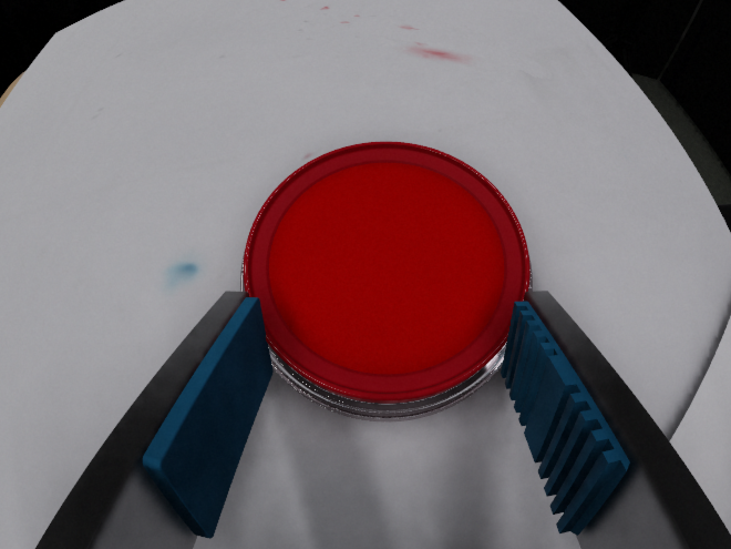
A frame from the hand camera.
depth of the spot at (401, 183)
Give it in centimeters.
~10.1 centimeters
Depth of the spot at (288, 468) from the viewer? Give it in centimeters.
~8.4 centimeters
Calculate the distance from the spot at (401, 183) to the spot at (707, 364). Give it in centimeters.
~12.5 centimeters
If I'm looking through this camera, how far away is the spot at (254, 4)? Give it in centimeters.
~19.2 centimeters
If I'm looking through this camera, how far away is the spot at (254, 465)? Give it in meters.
~0.085 meters
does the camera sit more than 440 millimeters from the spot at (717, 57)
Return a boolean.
True
